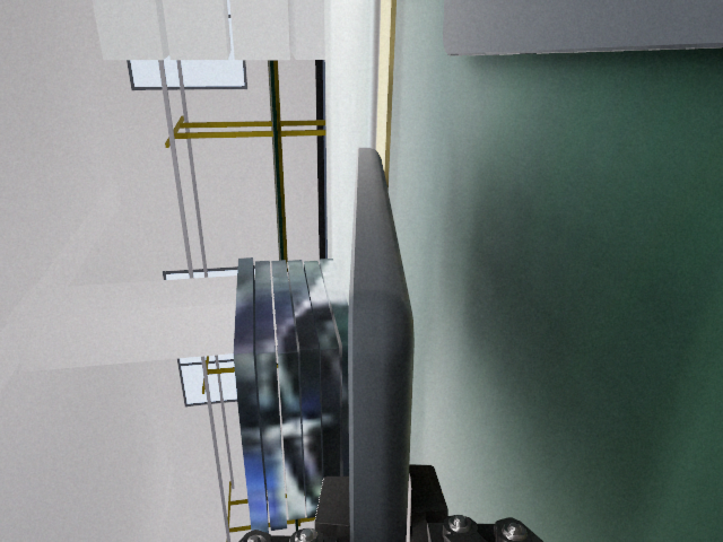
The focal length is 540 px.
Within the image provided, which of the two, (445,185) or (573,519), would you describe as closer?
(573,519)

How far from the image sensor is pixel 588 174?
17.3 centimetres

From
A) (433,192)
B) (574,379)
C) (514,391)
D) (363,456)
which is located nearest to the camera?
(363,456)

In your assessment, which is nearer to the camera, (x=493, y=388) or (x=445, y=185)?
(x=493, y=388)

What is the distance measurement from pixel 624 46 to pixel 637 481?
0.397ft

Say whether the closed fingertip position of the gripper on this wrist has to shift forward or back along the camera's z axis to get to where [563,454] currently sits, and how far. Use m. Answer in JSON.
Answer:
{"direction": "forward", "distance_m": 0.063}

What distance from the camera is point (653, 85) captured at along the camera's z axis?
0.142 m

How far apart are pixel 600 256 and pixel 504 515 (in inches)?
5.91

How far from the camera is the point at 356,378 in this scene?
95 millimetres

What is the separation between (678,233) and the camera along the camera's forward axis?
5.37 inches

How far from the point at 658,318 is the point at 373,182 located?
0.321ft

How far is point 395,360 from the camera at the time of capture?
9.5 cm

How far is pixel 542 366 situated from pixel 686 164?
101mm

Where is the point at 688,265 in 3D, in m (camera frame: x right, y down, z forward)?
(0.081, -0.001, 0.134)

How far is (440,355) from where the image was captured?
13.51 inches

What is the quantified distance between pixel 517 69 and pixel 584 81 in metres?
0.049

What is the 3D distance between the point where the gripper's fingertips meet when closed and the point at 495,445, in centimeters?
14.3

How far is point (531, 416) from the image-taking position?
0.732ft

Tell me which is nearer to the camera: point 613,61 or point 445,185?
point 613,61

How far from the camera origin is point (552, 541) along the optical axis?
212 millimetres

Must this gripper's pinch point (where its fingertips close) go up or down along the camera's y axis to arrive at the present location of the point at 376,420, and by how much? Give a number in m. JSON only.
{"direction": "up", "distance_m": 0.030}

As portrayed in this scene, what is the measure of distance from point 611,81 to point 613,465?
11.7cm

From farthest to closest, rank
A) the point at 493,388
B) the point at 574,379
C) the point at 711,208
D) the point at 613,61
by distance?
the point at 493,388, the point at 574,379, the point at 613,61, the point at 711,208

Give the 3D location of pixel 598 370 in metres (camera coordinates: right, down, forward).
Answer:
(0.077, 0.032, 0.175)

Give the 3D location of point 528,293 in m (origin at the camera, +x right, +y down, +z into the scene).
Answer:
(0.068, 0.009, 0.219)

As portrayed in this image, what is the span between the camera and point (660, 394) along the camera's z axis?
147mm

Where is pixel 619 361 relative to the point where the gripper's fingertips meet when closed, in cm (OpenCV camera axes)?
(7.4, -3.0, 2.6)
